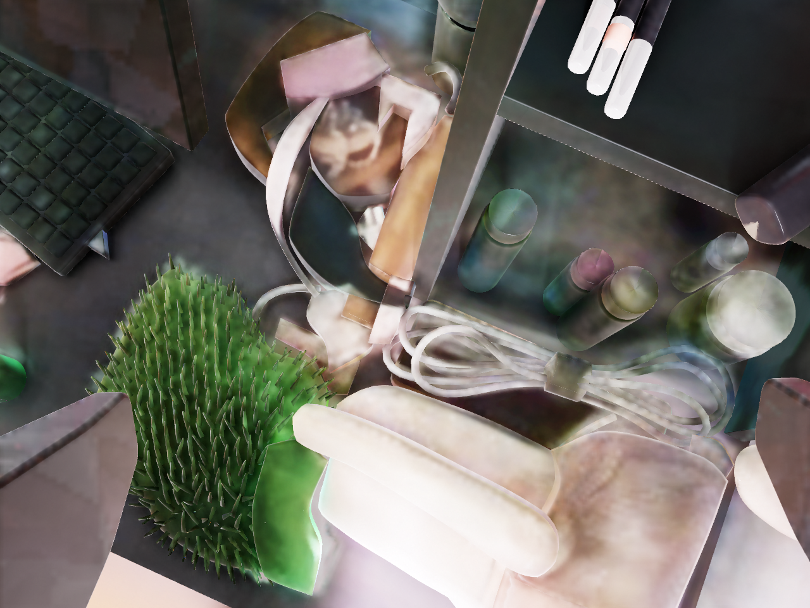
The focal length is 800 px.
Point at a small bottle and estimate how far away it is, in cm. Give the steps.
Location: (725, 247)
Edge pixels: (700, 247), (717, 277)
Size in the image = √((717 − 700)² + (277 − 247)²) = 34 px
Physical size ≈ 2.5 cm
Depth = focal length × physical size ÷ size in the image = 800 × 2.5 ÷ 34 = 58.8 cm
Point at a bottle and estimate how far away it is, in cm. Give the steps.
Location: (478, 272)
Edge pixels: (468, 241), (510, 264)
Size in the image = √((510 − 468)² + (264 − 241)²) = 48 px
Physical size ≈ 3.3 cm
Depth = focal length × physical size ÷ size in the image = 800 × 3.3 ÷ 48 = 55.0 cm
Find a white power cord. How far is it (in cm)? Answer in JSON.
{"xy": [571, 377], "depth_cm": 55.5}
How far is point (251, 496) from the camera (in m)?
0.52
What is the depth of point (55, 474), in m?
0.09
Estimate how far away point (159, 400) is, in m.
0.55
